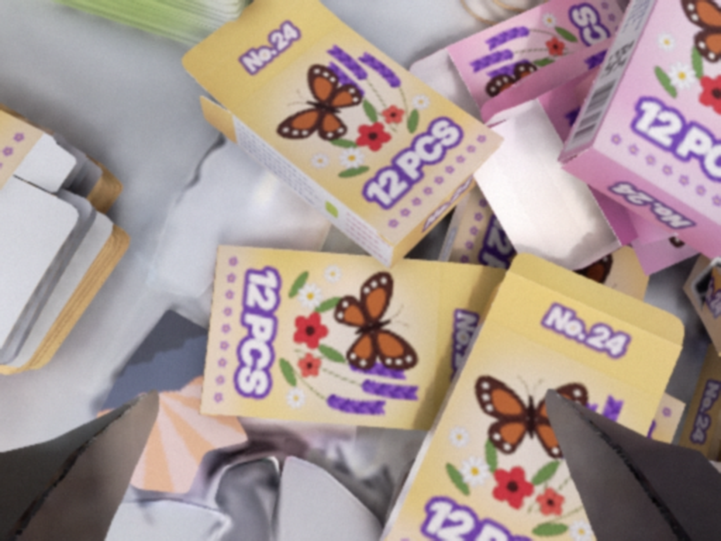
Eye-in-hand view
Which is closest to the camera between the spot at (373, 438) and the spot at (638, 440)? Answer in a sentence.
I'd say the spot at (638, 440).
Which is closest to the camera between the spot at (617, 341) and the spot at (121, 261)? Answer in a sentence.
I'd say the spot at (617, 341).
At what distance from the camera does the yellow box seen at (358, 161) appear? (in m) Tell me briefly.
0.242 m.
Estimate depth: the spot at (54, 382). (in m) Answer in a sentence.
That's 0.250 m.
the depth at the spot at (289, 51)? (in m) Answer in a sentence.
I'd estimate 0.262 m.
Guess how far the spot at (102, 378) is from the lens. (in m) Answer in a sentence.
It's about 0.253 m away.
